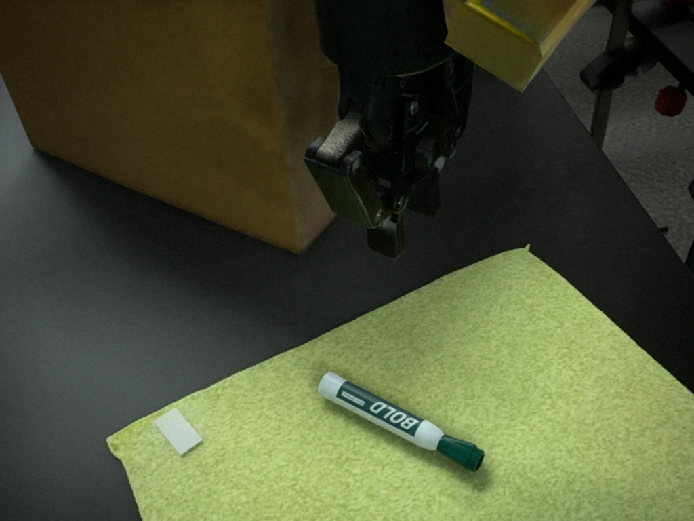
Please tell me the depth of point (x=85, y=397) as seen from the camera.
=> Approximately 58 cm
Tell me the distance from the viewpoint to the green marker near (x=412, y=429).
=> Approximately 51 cm
Tell me the distance from the viewpoint to point (x=671, y=293).
=> Approximately 60 cm
In this image, is point (x=575, y=499) over 100 cm away from the camera? Yes or no?
=> No
